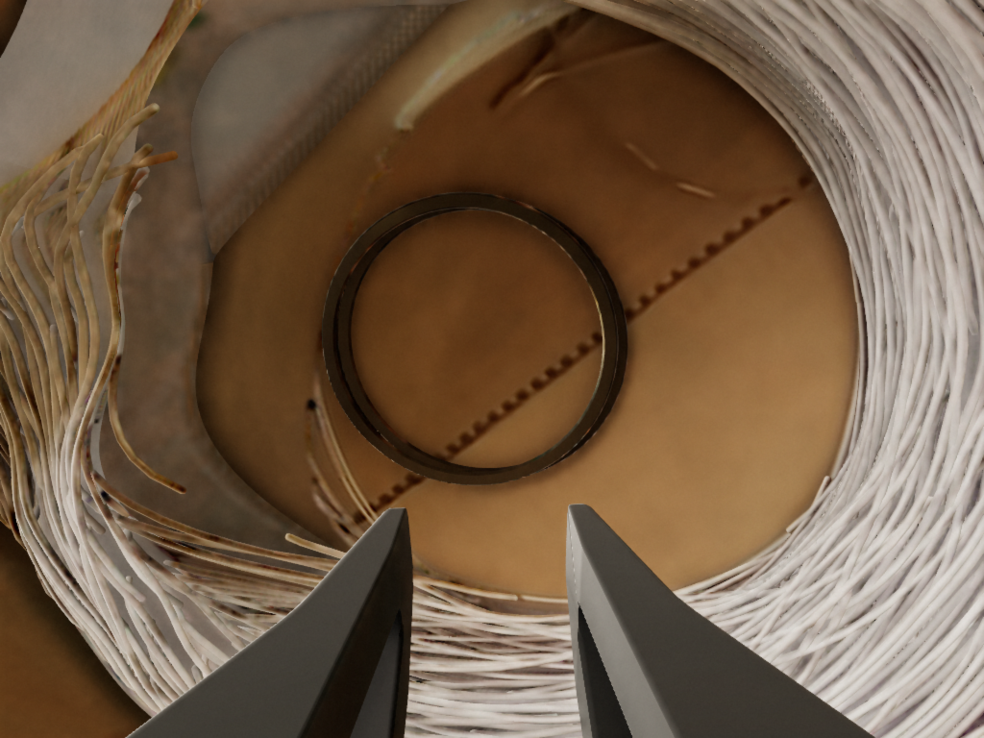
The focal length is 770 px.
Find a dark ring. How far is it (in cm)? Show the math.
Position in the image: (604, 311)
Edges: (322, 338), (617, 338)
Span in the image = 617 - 322 = 295 px
Physical span ≈ 9.3 cm
Distance from the camera = focal length × physical span / span in the image = 770 × 9.3 / 295 = 24.3 cm
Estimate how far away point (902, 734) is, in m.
0.22
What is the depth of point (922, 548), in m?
0.21
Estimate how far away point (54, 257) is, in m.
0.19
